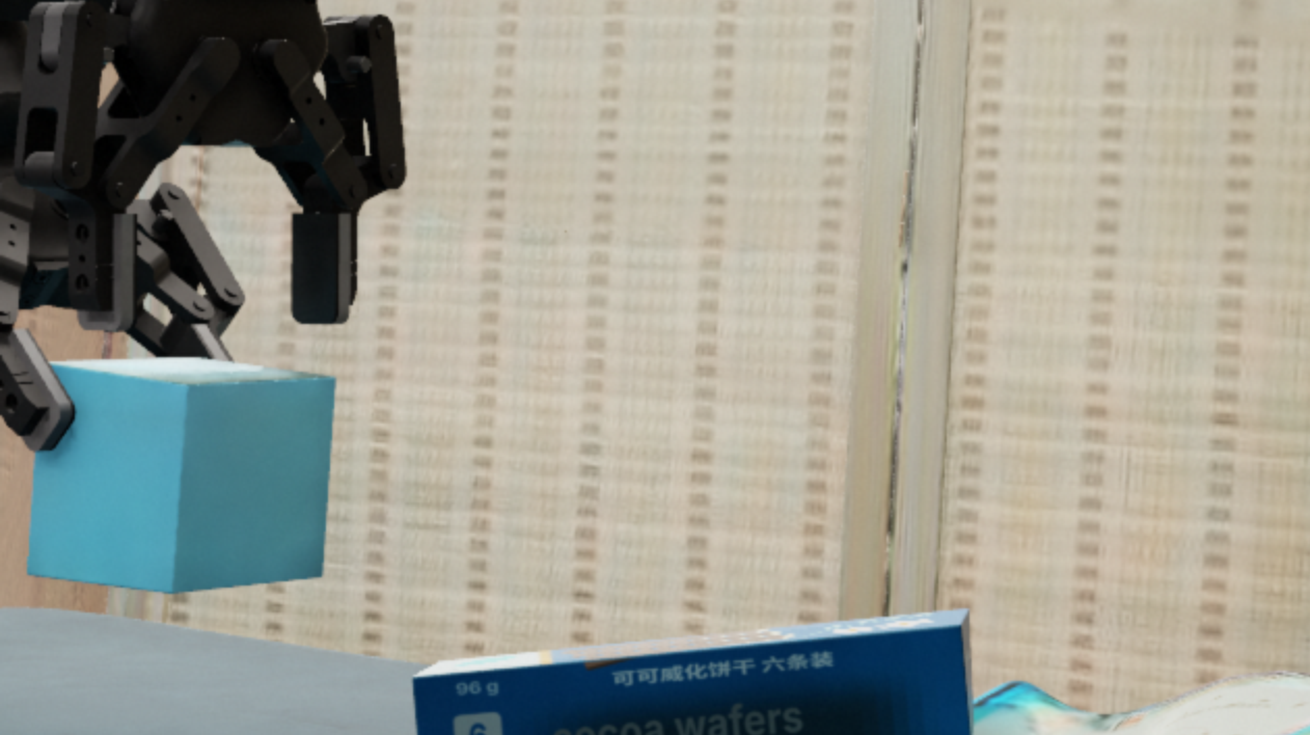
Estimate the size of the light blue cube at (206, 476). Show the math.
True size ~ 9.7 cm
Edge pixels: (33, 465), (327, 485)
Apparent size = sqrt((327 - 33)**2 + (485 - 465)**2) = 295 px
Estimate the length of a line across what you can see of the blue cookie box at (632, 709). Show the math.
True size ~ 20.7 cm
Edge pixels: (417, 729), (971, 679)
Apparent size = sqrt((971 - 417)**2 + (729 - 679)**2) = 556 px
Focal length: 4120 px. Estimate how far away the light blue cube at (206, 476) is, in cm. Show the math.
Distance = focal length * true size / apparent size = 4120 * 9.7 / 295 = 135.5 cm
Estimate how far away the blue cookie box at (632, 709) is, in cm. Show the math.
Distance = focal length * true size / apparent size = 4120 * 20.7 / 556 = 153.4 cm
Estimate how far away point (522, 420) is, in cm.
199.3
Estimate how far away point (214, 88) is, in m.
1.331
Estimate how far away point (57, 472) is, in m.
1.363
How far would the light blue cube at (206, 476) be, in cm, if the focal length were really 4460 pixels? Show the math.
Distance = focal length * true size / apparent size = 4460 * 9.7 / 295 = 146.7 cm
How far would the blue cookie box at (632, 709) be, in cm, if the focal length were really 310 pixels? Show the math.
Distance = focal length * true size / apparent size = 310 * 20.7 / 556 = 11.5 cm
